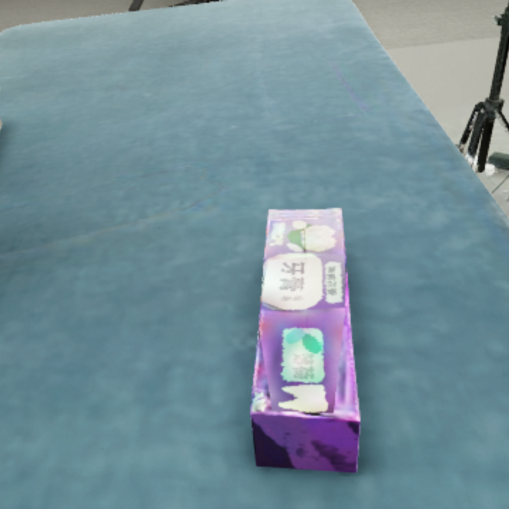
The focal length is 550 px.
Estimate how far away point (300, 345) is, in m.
0.30
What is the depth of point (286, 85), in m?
0.73
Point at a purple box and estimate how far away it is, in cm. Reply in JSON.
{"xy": [297, 306], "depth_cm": 32.7}
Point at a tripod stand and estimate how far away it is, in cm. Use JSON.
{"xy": [487, 123], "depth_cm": 132.7}
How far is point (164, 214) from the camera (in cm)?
51.0
